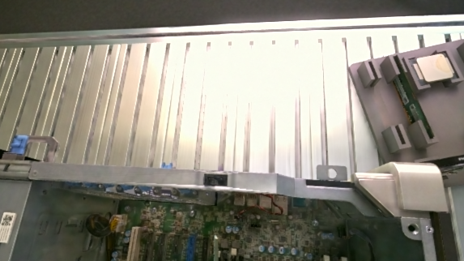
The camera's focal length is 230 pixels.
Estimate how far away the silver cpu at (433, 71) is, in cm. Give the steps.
Actual size ≈ 4.5 cm
Edge pixels: (430, 55), (435, 83)
Apparent size = √((435 − 430)² + (83 − 55)²) = 28 px
Depth = focal length × actual size / apparent size = 230 × 4.5 / 28 = 37.0 cm
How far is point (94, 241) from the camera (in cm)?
28.8
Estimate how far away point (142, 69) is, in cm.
44.3
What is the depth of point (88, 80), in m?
0.448
